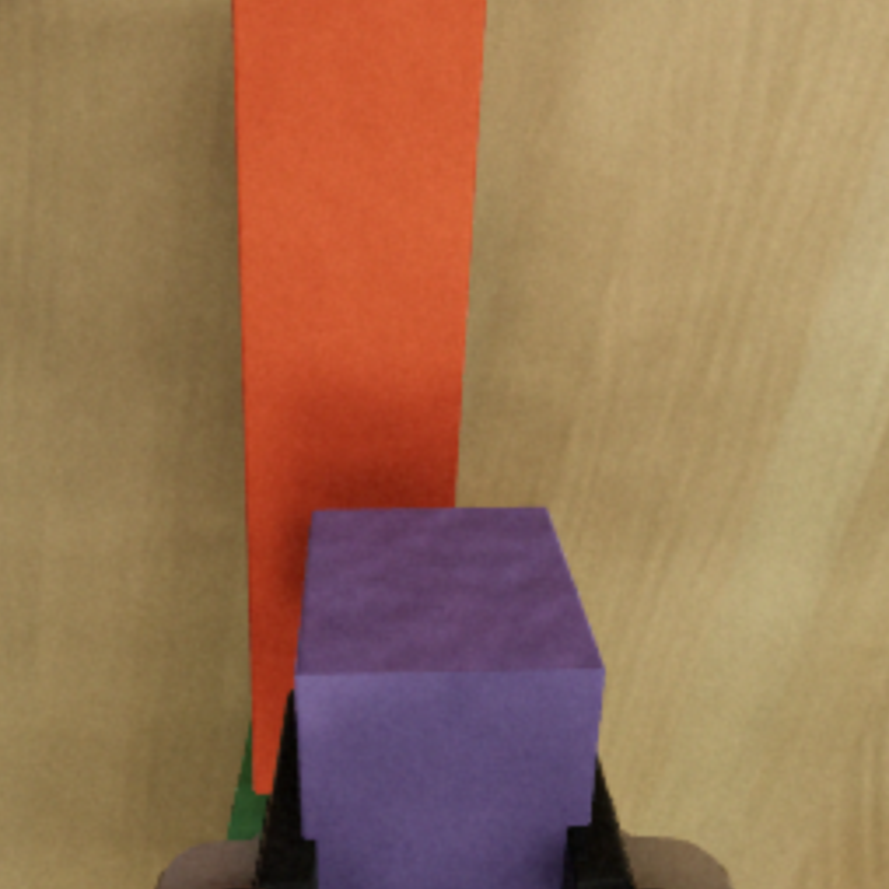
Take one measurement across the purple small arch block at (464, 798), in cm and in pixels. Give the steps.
Actual span ≈ 3.6 cm
Opposite edges: (301, 798), (591, 798)
Span in the image = 591 − 301 = 290 px
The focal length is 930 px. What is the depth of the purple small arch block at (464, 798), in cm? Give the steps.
Distance = focal length × actual span / span in the image = 930 × 3.6 / 290 = 11.5 cm
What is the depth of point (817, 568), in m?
0.25
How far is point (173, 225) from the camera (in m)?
0.22
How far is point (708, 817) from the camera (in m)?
0.28
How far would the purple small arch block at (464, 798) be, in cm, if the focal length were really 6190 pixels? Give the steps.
Distance = focal length × actual span / span in the image = 6190 × 3.6 / 290 = 76.8 cm
